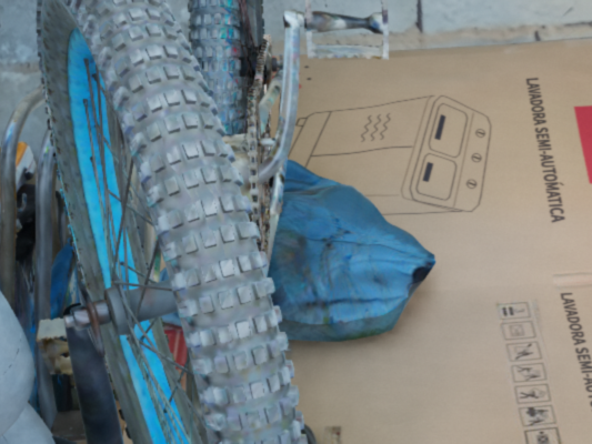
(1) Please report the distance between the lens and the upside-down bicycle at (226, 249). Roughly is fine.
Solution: around 3 ft
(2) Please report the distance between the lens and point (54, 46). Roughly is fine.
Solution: around 4 ft
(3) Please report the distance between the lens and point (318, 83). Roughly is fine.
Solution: around 9 ft
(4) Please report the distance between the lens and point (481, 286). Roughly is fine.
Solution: around 7 ft
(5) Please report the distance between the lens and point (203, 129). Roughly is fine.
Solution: around 3 ft
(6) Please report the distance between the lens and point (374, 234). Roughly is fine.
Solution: around 7 ft
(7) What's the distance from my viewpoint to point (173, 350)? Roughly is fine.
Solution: around 7 ft
